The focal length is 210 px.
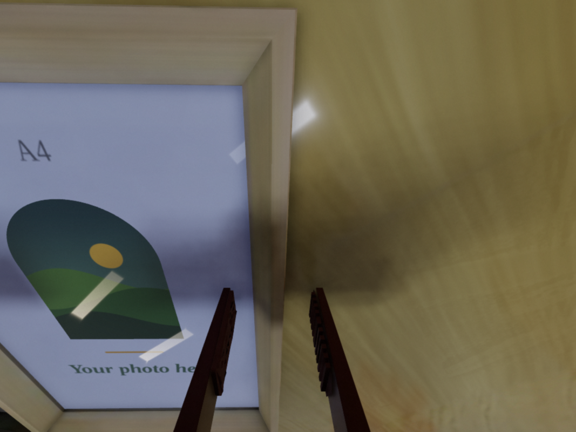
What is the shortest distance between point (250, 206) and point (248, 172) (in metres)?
0.017

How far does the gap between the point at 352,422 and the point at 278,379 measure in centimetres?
10.5

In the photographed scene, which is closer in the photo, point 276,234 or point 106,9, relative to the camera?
point 106,9

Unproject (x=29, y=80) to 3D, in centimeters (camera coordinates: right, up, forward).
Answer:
(-9.9, 5.2, 7.4)

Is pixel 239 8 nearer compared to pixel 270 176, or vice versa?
pixel 239 8

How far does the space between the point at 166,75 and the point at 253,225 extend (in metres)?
0.071

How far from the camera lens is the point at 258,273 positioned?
12.1 centimetres

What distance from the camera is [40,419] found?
18.0 centimetres

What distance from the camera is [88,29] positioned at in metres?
0.060

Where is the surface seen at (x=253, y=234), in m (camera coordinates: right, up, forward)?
(-0.020, -0.010, 0.111)

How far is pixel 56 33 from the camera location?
2.36 inches

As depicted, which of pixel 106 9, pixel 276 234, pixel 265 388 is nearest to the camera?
pixel 106 9

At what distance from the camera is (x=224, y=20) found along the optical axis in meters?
0.063

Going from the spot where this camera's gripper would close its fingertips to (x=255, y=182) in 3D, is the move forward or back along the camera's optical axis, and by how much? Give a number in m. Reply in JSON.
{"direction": "back", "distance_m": 0.034}

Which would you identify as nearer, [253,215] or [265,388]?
[253,215]

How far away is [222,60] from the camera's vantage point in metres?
0.072

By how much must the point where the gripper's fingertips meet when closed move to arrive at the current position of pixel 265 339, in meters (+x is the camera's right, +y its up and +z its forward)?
(-0.007, -0.032, 0.014)

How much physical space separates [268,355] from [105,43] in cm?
17.9

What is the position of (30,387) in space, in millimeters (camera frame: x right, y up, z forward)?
(-223, -146, 167)

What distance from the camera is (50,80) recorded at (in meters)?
0.074

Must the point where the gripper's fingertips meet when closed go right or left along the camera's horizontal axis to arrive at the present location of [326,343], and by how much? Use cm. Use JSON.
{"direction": "right", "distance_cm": 2.7}

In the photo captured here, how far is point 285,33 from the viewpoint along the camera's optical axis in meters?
0.066

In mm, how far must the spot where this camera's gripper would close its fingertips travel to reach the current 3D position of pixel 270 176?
80

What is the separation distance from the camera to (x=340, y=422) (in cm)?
8.1

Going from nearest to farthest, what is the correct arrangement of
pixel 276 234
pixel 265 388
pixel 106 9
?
pixel 106 9, pixel 276 234, pixel 265 388

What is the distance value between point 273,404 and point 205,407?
0.133 m

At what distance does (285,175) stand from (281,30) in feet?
0.150
